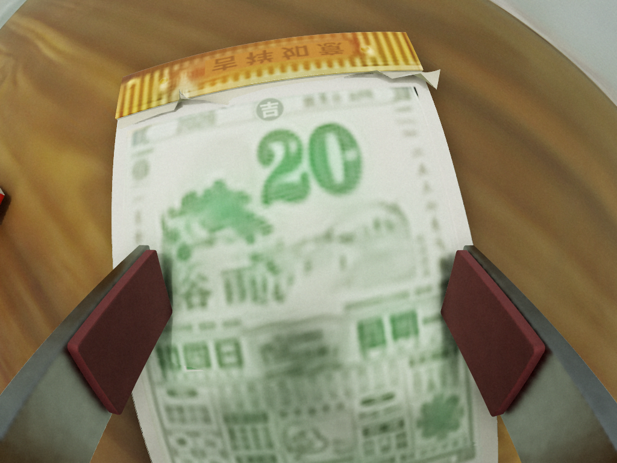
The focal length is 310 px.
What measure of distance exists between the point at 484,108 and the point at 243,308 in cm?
14.1

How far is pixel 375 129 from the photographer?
0.332 ft

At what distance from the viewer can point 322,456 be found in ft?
0.27

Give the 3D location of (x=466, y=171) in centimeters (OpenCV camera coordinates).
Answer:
(6.9, -2.6, 11.9)

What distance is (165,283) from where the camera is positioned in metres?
0.09

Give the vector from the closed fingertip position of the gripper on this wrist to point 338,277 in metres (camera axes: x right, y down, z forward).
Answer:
(0.010, -0.002, 0.006)

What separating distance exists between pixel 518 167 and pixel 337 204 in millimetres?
97

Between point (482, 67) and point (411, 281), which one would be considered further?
point (482, 67)

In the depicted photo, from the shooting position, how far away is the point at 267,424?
0.276ft

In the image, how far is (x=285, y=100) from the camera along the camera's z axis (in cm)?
10.4

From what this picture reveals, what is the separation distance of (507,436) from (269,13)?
0.24 metres

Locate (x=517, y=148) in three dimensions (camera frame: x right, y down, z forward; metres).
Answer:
(0.102, -0.041, 0.122)

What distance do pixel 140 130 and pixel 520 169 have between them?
0.17 metres

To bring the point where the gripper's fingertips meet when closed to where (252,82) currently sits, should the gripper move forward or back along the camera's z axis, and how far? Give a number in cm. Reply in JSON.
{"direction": "forward", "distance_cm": 1.8}

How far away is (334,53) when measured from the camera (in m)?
0.11

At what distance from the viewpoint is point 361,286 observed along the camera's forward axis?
0.09 metres

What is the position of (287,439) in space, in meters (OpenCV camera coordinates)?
(-0.007, 0.068, 0.083)

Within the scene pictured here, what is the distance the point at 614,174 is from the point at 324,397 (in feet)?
0.69

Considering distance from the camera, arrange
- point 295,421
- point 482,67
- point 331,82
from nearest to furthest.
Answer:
1. point 295,421
2. point 331,82
3. point 482,67

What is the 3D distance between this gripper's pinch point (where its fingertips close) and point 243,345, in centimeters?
2.8

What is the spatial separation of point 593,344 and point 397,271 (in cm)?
12.9

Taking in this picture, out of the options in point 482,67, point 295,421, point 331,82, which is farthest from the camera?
point 482,67

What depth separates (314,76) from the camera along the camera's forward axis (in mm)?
105

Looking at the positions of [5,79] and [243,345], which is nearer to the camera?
[243,345]

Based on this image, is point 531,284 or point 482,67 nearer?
point 531,284

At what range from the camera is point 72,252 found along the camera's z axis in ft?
0.37

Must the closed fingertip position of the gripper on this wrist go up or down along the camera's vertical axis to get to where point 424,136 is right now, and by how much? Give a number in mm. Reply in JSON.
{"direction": "up", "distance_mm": 50}
